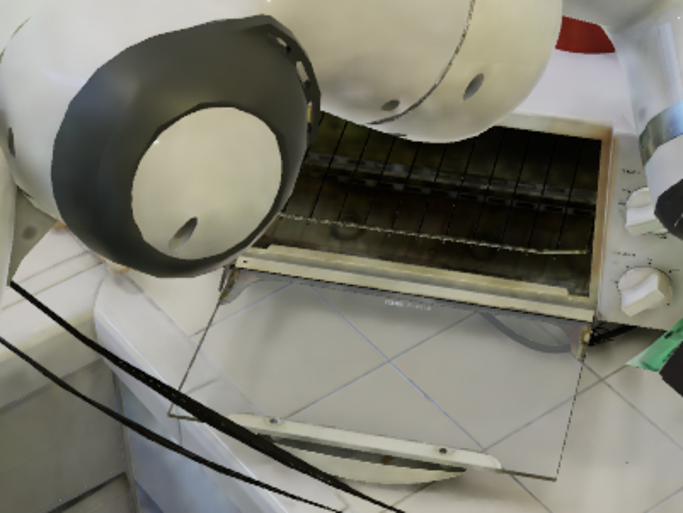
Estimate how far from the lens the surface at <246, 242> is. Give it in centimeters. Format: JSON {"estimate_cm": 82}
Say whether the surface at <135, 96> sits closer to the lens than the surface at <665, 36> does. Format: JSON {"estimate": true}
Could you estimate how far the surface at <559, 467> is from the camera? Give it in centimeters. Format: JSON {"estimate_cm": 136}
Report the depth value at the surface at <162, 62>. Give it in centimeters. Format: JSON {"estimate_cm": 79}
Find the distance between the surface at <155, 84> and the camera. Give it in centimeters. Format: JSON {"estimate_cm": 78}
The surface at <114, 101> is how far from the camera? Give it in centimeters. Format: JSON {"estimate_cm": 78}
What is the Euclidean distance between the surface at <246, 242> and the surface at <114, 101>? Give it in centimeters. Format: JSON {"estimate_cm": 9}
